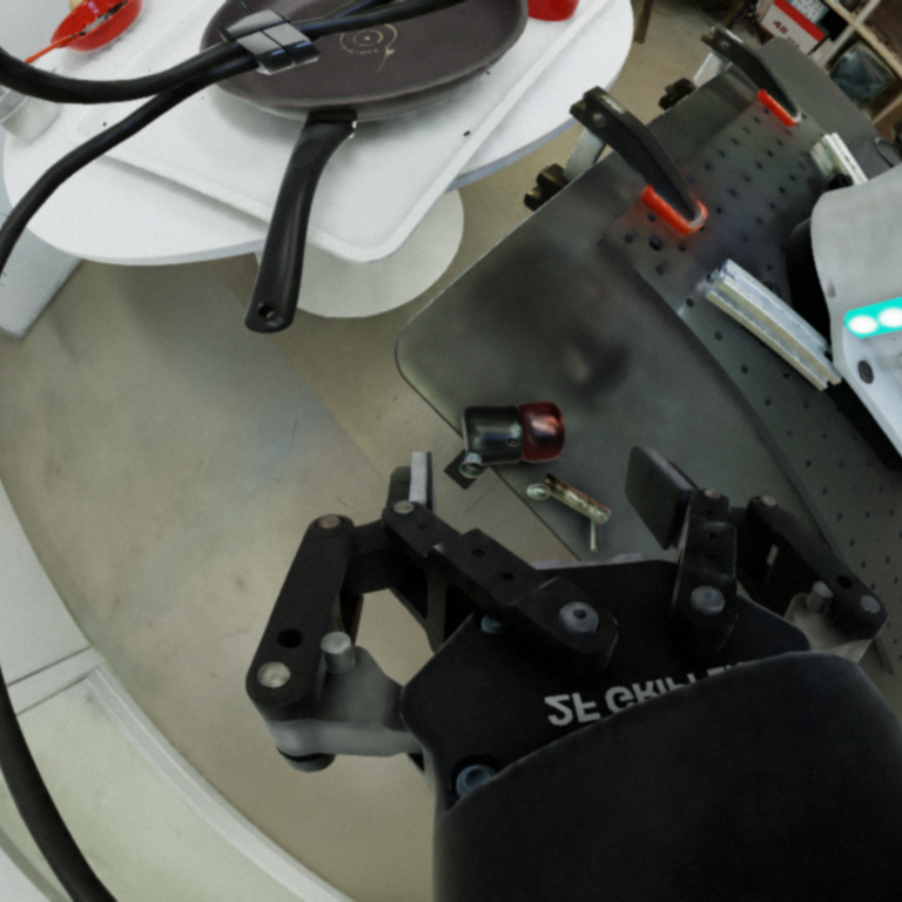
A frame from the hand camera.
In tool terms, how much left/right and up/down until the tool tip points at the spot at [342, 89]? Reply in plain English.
To aim the arm at the spot at [342, 89], jog it 0.117 m to the left and 0.244 m up.
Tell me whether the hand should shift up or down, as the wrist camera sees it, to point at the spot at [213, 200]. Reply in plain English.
The gripper, to aim squarely at the spot at [213, 200], must move in the image up.
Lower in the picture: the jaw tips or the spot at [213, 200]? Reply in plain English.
The jaw tips are lower in the picture.
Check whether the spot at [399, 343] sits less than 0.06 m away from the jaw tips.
nope
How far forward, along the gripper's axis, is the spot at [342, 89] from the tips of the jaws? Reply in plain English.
Along the tool axis, the spot at [342, 89] sits beyond the tool tip by 0.280 m.
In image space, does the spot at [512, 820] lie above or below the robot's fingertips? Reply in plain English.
In the picture, the spot at [512, 820] is below the robot's fingertips.
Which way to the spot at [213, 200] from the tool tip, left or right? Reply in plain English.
Relative to my fingers, the spot at [213, 200] is on my left.
